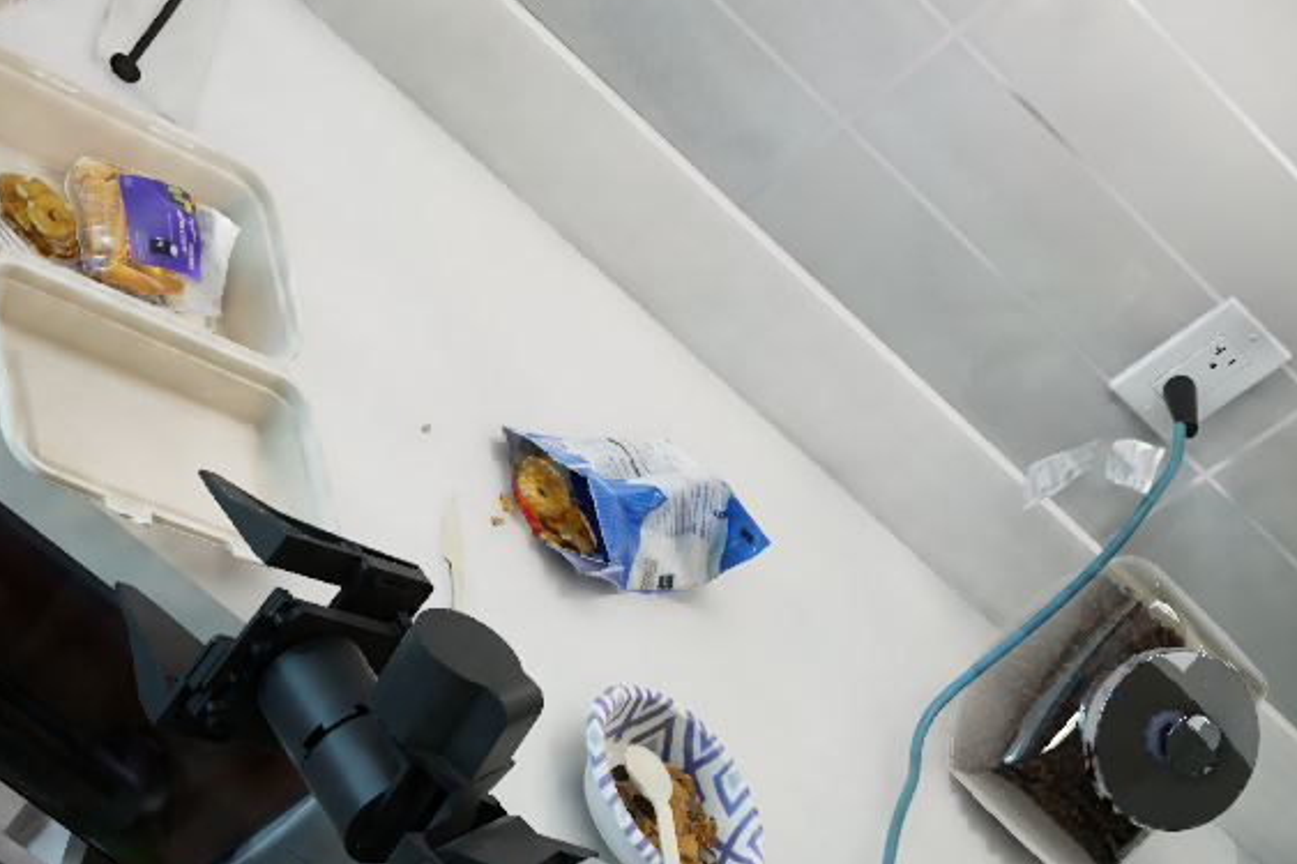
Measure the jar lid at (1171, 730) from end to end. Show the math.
True size ~ 12.8 cm
Edges: (1171, 648), (1171, 831)
Size in the image = 831 - 648 = 183 px
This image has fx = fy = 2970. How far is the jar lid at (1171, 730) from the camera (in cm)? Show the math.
Depth = focal length * true size / size in the image = 2970 * 12.8 / 183 = 207.7 cm
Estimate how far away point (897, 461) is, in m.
2.242
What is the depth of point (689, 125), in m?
2.099
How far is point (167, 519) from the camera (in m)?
1.554
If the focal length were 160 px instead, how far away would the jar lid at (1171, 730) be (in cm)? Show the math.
Depth = focal length * true size / size in the image = 160 * 12.8 / 183 = 11.2 cm
